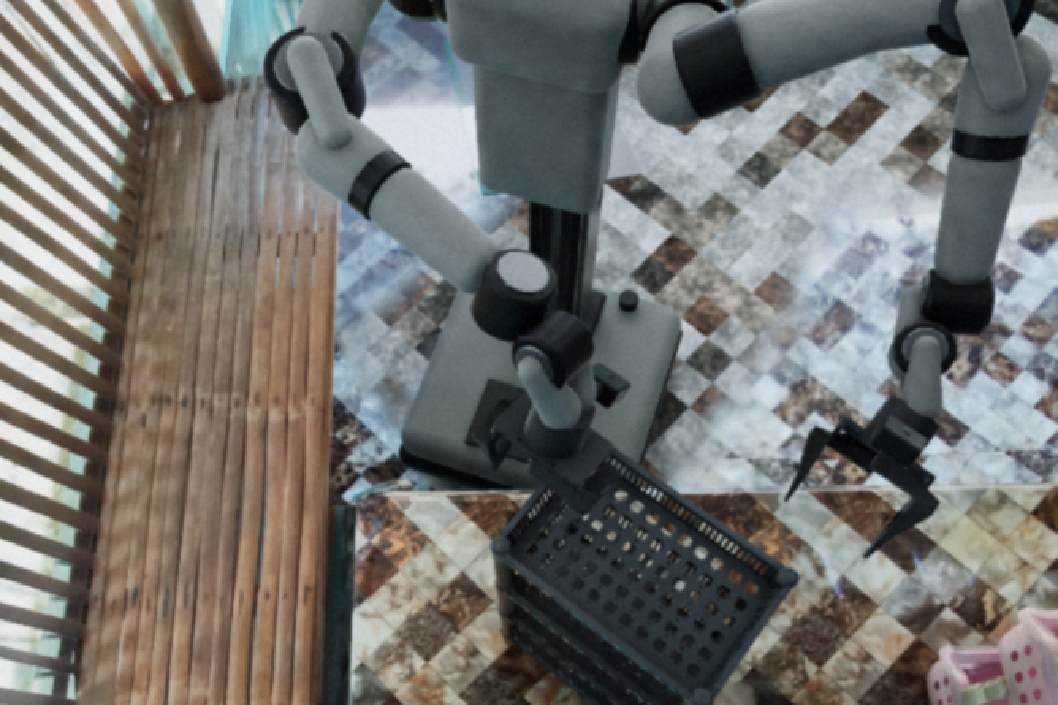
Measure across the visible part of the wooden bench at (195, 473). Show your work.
Actual size ≈ 36.5 cm
Edges: (106, 469), (329, 480)
Apparent size = sqrt((329 - 106)^2 + (480 - 469)^2) = 223 px
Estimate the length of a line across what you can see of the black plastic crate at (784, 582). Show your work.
Actual size ≈ 25.6 cm
Edges: (532, 493), (750, 646)
Apparent size = sqrt((750 - 532)^2 + (646 - 493)^2) = 266 px
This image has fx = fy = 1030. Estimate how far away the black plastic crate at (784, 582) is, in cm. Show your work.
Depth = focal length * actual size / apparent size = 1030 * 25.6 / 266 = 99.1 cm
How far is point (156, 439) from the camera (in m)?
1.671
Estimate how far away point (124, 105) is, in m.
1.898
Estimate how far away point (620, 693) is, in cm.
129.4
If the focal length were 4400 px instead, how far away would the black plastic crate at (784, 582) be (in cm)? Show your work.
Depth = focal length * actual size / apparent size = 4400 * 25.6 / 266 = 423.5 cm
